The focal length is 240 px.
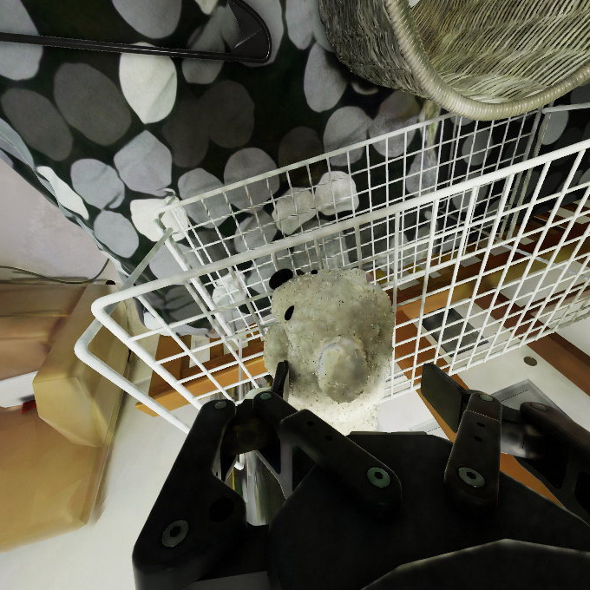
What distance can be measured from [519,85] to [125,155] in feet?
1.579

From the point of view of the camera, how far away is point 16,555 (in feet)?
3.542

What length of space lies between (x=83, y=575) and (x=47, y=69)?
5.345 ft

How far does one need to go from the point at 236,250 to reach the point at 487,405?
48.0cm

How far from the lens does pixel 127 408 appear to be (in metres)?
1.482

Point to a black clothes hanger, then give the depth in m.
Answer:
(253, 44), 0.327 m

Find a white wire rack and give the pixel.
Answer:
[163, 209]

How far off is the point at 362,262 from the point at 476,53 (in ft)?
1.134

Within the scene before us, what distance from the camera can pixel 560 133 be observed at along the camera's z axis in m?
0.524

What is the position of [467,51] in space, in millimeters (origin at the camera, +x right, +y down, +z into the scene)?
(221, -306, 297)

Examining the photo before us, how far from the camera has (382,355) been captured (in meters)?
0.150

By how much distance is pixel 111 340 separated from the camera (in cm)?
112.5

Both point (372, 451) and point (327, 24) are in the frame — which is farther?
point (327, 24)

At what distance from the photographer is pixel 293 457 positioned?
8.3cm

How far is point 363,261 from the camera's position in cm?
16.3

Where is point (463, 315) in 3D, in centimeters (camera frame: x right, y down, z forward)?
(105.4, 13.8, 139.5)

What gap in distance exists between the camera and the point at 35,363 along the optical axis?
102.2 centimetres

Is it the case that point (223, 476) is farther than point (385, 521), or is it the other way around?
point (223, 476)

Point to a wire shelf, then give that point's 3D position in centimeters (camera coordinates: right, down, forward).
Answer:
(302, 239), at (0.6, -3.2, 14.4)

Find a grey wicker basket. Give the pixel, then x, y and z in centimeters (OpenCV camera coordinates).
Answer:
(370, 7), at (5.9, -21.4, 18.2)

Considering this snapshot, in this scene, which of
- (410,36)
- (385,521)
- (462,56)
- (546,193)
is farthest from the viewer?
(546,193)
